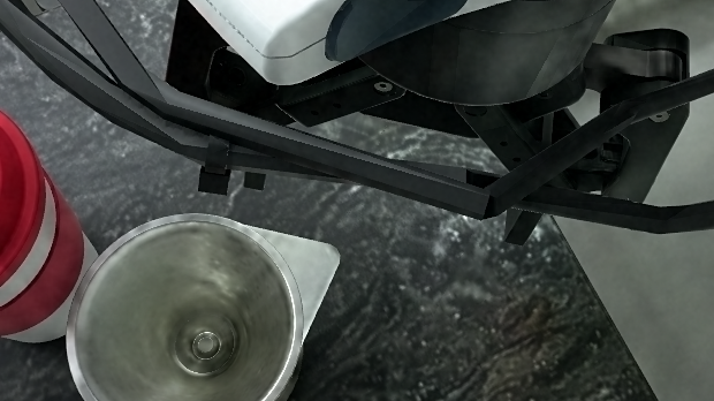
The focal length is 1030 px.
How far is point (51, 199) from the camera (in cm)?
45.3
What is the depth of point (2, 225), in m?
0.402
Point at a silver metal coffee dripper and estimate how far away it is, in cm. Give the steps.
Pixel: (199, 287)
Edges: (68, 315), (315, 315)
Apparent span = 315 - 68 = 247 px
Real span ≈ 11.5 cm
Distance = focal length · real span / apparent span = 1030 · 11.5 / 247 = 48.0 cm
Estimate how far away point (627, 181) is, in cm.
31.3
